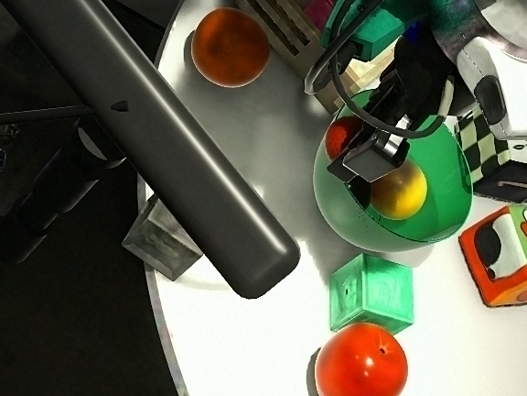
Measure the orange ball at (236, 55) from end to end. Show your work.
Actual size ≈ 7.1 cm
Edge pixels: (201, 20), (257, 76)
Size in the image = sqrt((257 - 201)^2 + (76 - 20)^2) = 79 px
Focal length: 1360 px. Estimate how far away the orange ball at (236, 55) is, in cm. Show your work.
Depth = focal length * actual size / size in the image = 1360 * 7.1 / 79 = 122.2 cm
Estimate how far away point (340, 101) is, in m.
1.290
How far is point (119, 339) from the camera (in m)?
1.948
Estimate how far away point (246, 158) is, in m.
1.229
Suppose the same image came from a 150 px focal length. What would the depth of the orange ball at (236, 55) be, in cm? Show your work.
Depth = focal length * actual size / size in the image = 150 * 7.1 / 79 = 13.5 cm
